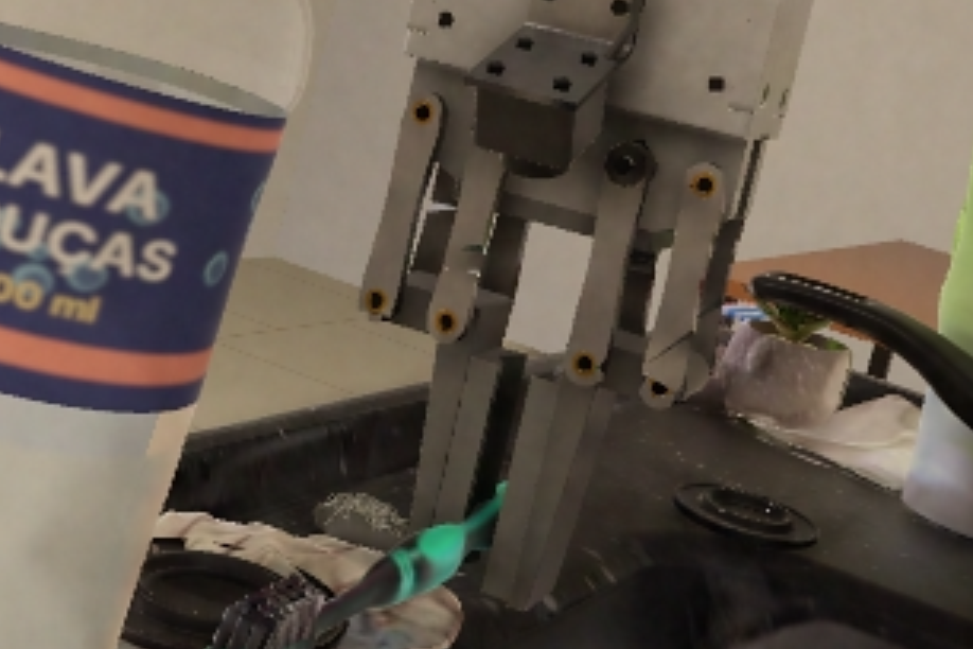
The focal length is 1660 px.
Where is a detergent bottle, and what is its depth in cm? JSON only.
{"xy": [23, 287], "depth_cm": 23.7}
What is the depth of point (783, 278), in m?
0.815
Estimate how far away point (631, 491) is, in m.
0.734
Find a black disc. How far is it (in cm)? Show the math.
Position in the image: (774, 516)
Edge pixels: (674, 492), (816, 540)
Size in the image = √((816 − 674)² + (540 − 492)²) = 150 px
Actual size ≈ 6.5 cm
Distance from the camera = focal length × actual size / size in the image = 1660 × 6.5 / 150 = 71.9 cm
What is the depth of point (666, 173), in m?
0.395
